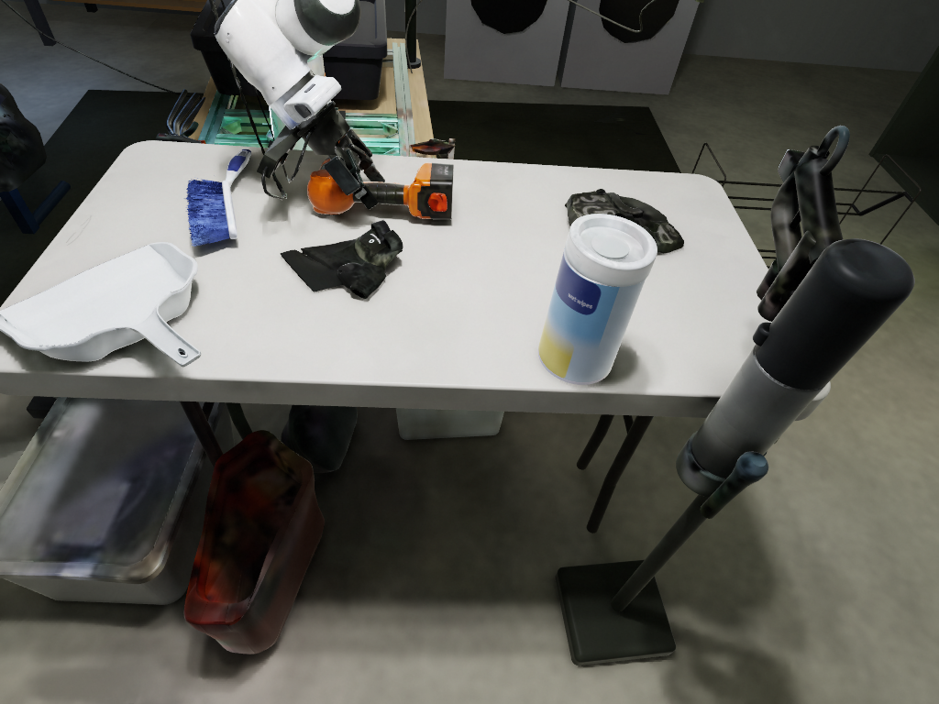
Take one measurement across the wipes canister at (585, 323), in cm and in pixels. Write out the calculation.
True size ≈ 10.6 cm
Endpoints: (548, 309), (623, 337)
Apparent size = √((623 − 548)² + (337 − 309)²) = 80 px
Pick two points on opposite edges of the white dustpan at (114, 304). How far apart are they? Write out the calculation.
True size ≈ 24.1 cm
Endpoints: (13, 304), (188, 304)
Apparent size = 188 − 13 = 175 px
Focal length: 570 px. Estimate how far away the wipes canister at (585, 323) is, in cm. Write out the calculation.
Depth = focal length × true size ÷ apparent size = 570 × 10.6 ÷ 80 = 75.5 cm
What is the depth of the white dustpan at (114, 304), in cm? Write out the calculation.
Depth = focal length × true size ÷ apparent size = 570 × 24.1 ÷ 175 = 78.5 cm
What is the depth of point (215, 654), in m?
1.313
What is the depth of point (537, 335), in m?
0.859
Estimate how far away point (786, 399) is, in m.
0.630
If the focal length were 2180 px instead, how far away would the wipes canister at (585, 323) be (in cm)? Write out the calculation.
Depth = focal length × true size ÷ apparent size = 2180 × 10.6 ÷ 80 = 288.9 cm
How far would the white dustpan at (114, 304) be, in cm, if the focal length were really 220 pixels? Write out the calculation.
Depth = focal length × true size ÷ apparent size = 220 × 24.1 ÷ 175 = 30.3 cm
